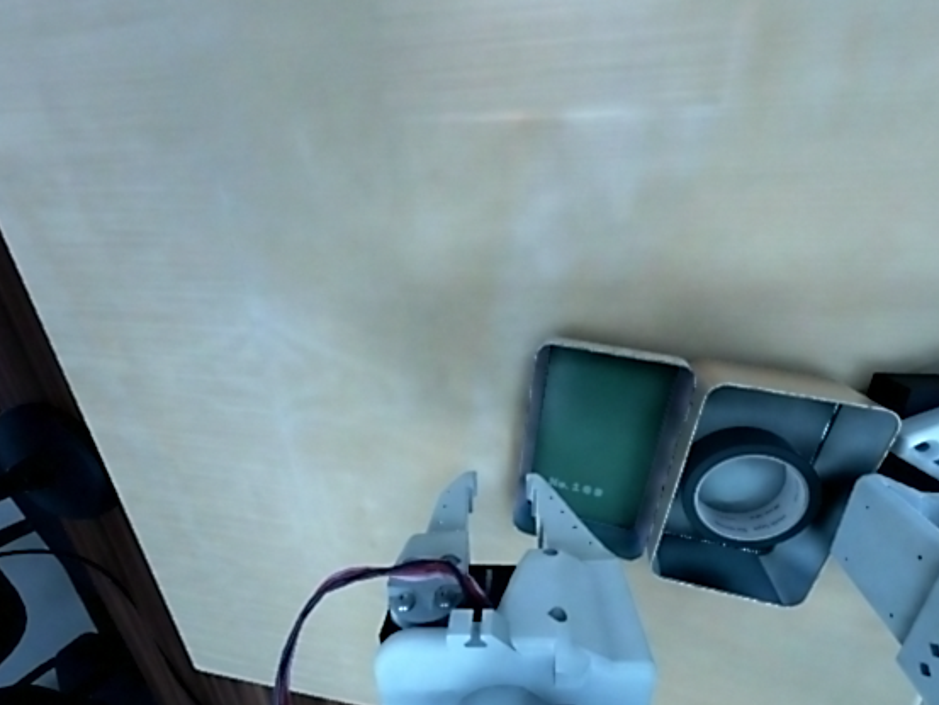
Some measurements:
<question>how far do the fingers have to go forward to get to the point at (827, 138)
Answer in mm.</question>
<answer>~26 millimeters</answer>
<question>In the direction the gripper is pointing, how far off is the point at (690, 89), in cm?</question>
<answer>~3.6 centimeters</answer>
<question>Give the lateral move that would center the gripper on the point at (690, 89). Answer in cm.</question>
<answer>right 8.3 centimeters</answer>
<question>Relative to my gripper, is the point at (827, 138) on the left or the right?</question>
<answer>right</answer>
